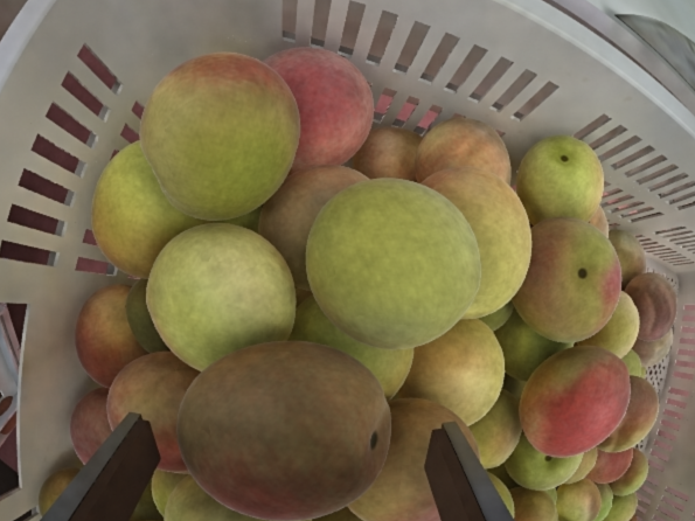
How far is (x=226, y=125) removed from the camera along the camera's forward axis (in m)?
0.086

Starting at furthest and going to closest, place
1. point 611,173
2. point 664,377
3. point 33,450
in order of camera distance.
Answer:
point 664,377 → point 611,173 → point 33,450

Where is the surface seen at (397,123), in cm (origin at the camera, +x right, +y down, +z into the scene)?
(3.1, -8.3, 20.3)

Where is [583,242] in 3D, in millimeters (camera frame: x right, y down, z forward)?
(100, -6, 128)

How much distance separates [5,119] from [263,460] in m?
0.126

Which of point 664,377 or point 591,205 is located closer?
point 591,205

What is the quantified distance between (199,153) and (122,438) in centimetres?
7.8

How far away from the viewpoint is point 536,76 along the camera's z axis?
4.93 inches

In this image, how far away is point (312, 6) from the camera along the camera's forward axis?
11.6 centimetres

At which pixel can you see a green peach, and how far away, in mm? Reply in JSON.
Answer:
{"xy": [423, 268], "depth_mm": 88}

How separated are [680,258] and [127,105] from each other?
495 mm

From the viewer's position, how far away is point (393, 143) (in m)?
0.186

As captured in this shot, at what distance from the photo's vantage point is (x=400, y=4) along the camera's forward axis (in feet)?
0.354

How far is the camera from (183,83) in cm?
8.2

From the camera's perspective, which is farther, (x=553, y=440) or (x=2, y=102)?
(x=553, y=440)

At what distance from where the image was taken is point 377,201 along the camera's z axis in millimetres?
96

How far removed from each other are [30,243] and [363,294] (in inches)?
4.88

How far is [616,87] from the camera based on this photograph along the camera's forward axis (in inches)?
4.42
